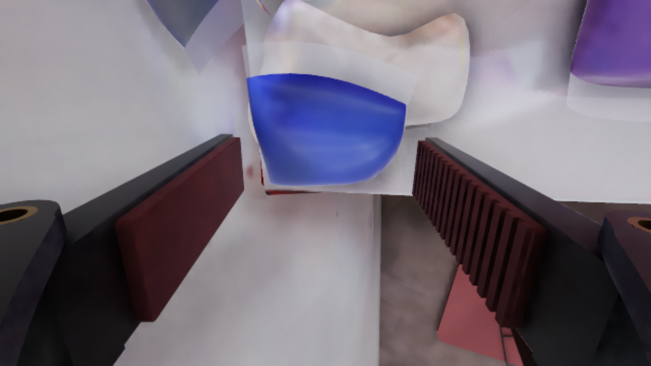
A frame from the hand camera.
Is the blue bag near (289, 86) nearer to the camera than the surface at (159, 224), or the other way round?
the surface at (159, 224)
depth of the surface at (434, 120)
Answer in inches.
5.1 inches
Distance of the surface at (507, 203) from the lens? Answer in inches.
2.5 inches
I'd like the distance from the camera to the surface at (179, 229). Answer in inches.
2.7 inches
What's the distance from my viewpoint to the surface at (268, 98)? Answer in inches.
4.0 inches
Estimate the camera's range to the surface at (476, 304). Answer in inches.
37.1 inches
From the surface at (434, 120), how far is the blue bag near (289, 86)? Answer in inches.
2.4 inches
Measure how far the surface at (439, 177) and the surface at (476, 304) are from each other. Answer in inches.
39.8 inches
